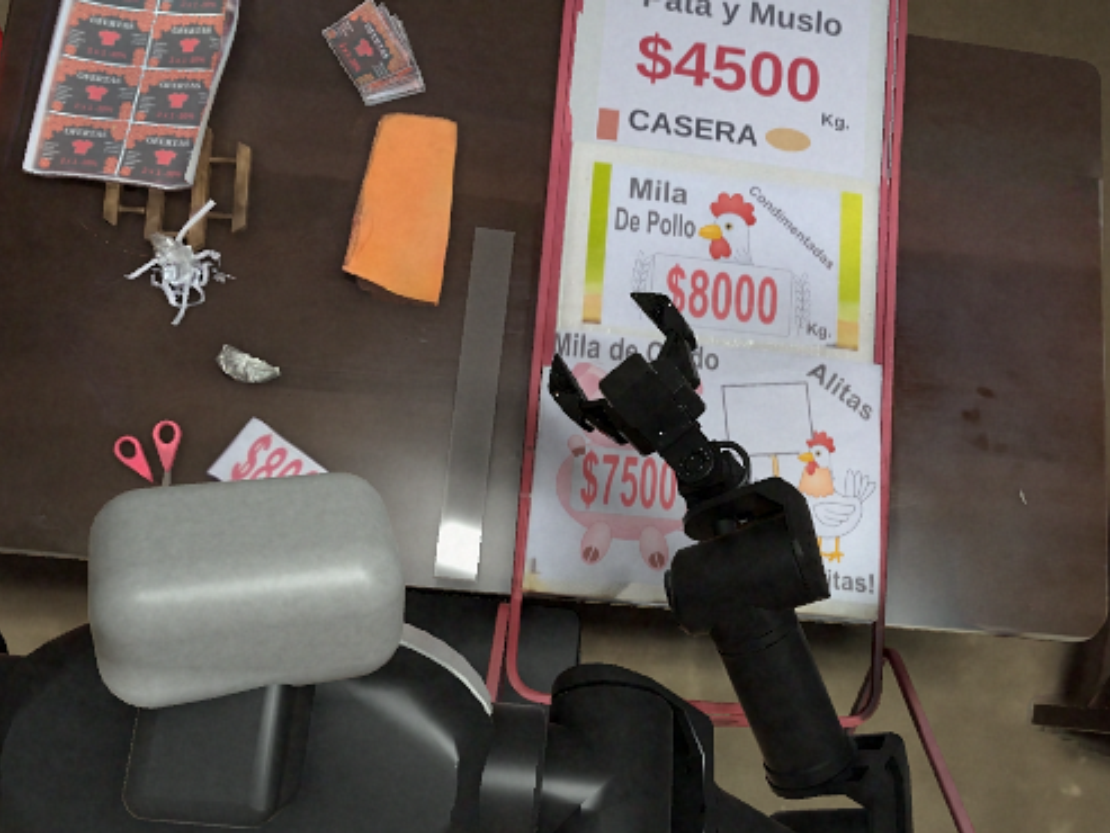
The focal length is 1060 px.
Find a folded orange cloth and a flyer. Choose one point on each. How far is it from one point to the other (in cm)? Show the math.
Folded orange cloth: pixel (399, 262), depth ~ 127.2 cm
Flyer: pixel (377, 55), depth ~ 131.9 cm
Difference across the image ~ 27.0 cm
Depth difference = 131.9 - 127.2 = 4.7 cm
Straight-line distance = sqrt(difference across the image**2 + depth difference**2) = sqrt(27.0**2 + 4.7**2) = 27.4 cm
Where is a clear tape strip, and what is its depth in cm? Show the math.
Location: (449, 566)
Edges: (454, 580), (496, 229)
Span in the image = sqrt((496 - 454)**2 + (580 - 229)**2) = 354 px
Physical span ~ 43.2 cm
Depth = focal length * physical span / span in the image = 1060 * 43.2 / 354 = 129.4 cm
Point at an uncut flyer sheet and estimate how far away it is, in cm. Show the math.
Location: (84, 91)
Edges: (45, 65), (211, 104)
Span in the image = sqrt((211 - 45)**2 + (104 - 65)**2) = 171 px
Physical span ~ 19.8 cm
Depth = focal length * physical span / span in the image = 1060 * 19.8 / 171 = 122.7 cm
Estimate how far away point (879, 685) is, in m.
1.264
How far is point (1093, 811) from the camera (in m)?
2.076
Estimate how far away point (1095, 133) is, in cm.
144.3
